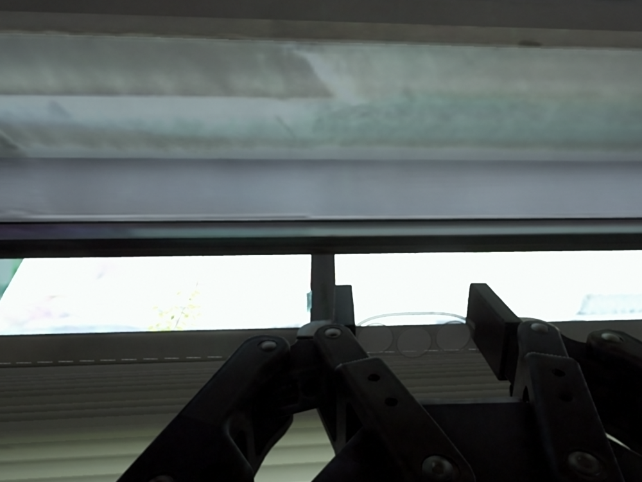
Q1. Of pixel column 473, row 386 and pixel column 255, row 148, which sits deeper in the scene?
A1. pixel column 255, row 148

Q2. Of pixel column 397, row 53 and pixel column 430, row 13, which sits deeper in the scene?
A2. pixel column 430, row 13

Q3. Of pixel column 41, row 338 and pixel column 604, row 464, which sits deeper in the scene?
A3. pixel column 41, row 338

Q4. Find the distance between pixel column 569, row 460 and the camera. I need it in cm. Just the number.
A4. 6.7

